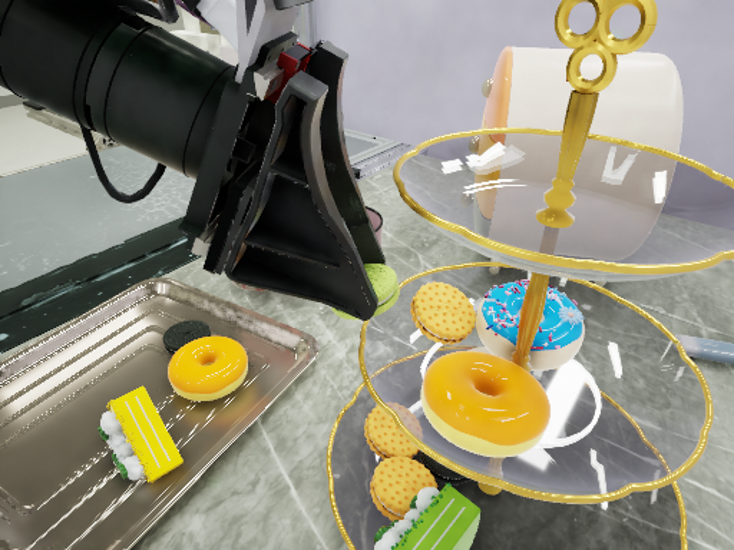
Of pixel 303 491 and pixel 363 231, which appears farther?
pixel 303 491

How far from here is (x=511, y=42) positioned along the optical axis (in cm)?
83.6

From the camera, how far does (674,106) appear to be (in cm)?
47.8

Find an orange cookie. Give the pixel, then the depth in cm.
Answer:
[437, 308], 33.6 cm

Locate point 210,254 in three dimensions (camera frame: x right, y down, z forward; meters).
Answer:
(-0.071, -0.009, 0.223)

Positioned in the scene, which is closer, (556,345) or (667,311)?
(556,345)

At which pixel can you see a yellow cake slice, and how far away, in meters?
(135, 437), 0.372 meters

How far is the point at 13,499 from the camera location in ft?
1.167

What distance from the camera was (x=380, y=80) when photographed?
1029mm

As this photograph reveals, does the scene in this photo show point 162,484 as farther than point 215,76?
Yes

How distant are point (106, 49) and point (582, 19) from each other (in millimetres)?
769

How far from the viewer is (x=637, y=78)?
49.5cm

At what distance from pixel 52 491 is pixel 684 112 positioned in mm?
885

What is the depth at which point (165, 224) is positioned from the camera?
727 mm

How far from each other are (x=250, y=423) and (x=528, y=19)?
765mm

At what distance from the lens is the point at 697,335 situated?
526 mm

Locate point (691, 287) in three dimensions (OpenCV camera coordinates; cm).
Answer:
(40.0, 1.5, 60.4)

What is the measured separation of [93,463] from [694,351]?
553 mm

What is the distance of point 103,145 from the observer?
1.004 metres

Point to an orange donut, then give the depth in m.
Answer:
(505, 421), 0.241 m
